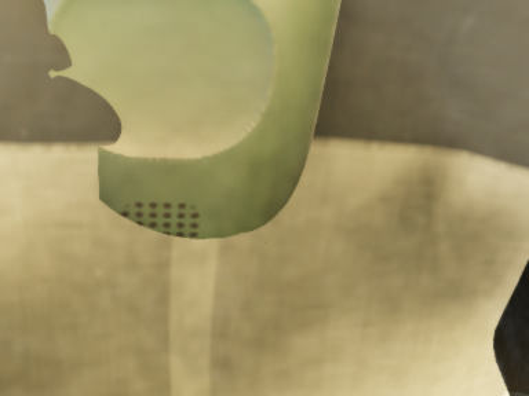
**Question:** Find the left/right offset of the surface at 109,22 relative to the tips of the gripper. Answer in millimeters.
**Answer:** Close to 9 millimeters to the left.

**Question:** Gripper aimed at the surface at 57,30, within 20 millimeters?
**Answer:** no

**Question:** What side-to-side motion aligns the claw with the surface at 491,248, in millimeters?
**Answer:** It comes to 55 millimeters to the right.

